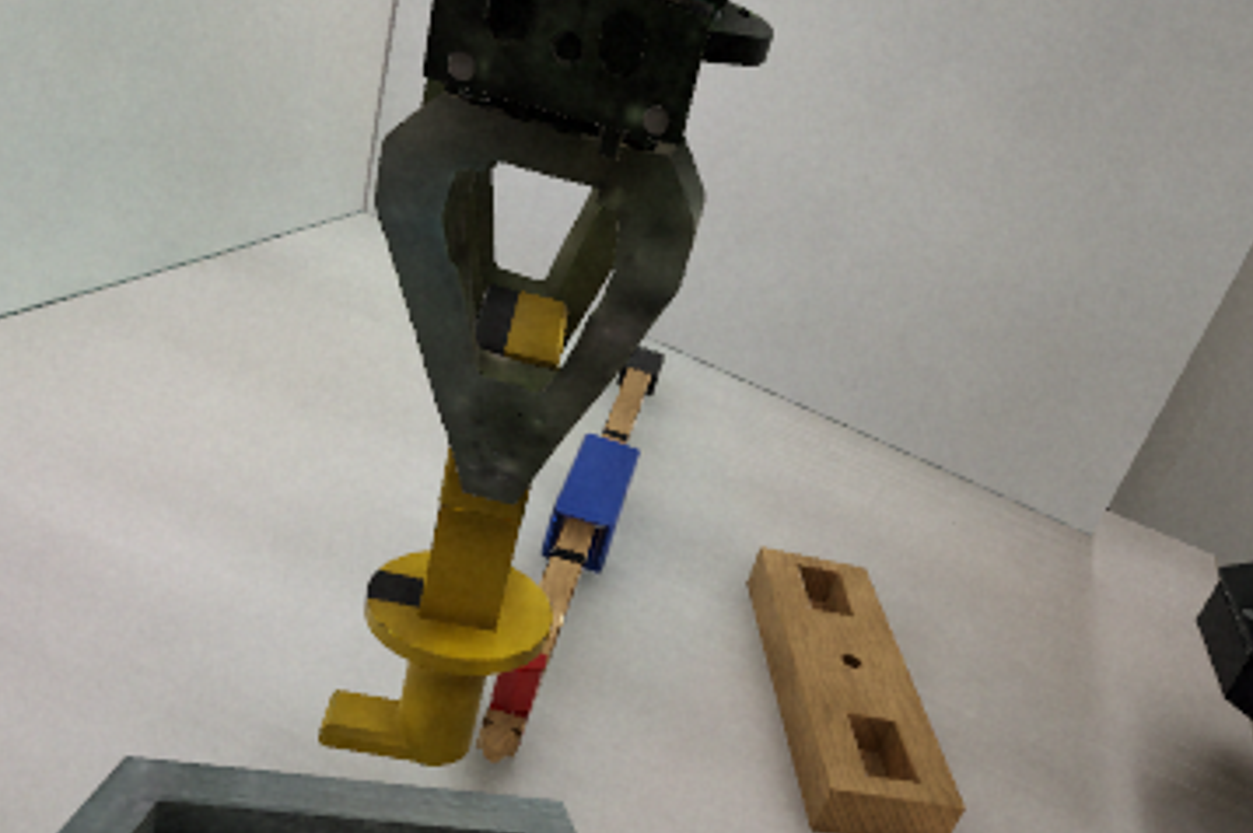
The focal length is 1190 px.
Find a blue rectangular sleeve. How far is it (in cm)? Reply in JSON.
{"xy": [603, 474], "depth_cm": 64.5}
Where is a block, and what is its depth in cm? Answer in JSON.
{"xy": [841, 694], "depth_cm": 55.4}
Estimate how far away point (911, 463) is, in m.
0.893
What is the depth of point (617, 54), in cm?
15.8
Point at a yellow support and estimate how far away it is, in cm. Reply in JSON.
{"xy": [474, 586], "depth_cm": 27.0}
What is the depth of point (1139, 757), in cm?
64.4
